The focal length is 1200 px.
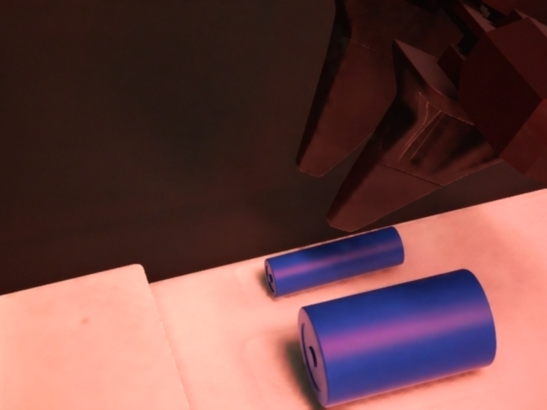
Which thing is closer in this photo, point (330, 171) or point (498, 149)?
point (498, 149)

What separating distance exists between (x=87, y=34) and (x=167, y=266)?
175 mm

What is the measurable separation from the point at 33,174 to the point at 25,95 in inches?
2.37

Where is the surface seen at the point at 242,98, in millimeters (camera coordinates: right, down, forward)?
(-14, -48, 545)

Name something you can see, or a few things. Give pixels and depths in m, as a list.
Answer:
- thin blue rod (312, 259): 0.432 m
- large blue cylinder (416, 333): 0.382 m

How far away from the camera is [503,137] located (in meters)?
0.306

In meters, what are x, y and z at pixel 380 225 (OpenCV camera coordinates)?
(0.042, 0.008, 0.475)

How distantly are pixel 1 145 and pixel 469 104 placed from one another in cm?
26.7

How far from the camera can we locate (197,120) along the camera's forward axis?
533 millimetres

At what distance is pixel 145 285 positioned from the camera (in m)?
0.425

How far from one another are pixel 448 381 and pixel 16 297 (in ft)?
0.502

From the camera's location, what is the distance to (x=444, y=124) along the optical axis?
37.6 cm

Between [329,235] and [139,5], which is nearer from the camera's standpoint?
[329,235]

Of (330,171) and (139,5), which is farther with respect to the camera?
(139,5)

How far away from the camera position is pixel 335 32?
41.1cm

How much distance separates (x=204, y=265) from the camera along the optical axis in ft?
1.516

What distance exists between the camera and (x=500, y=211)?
468 millimetres

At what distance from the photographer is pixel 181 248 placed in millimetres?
470
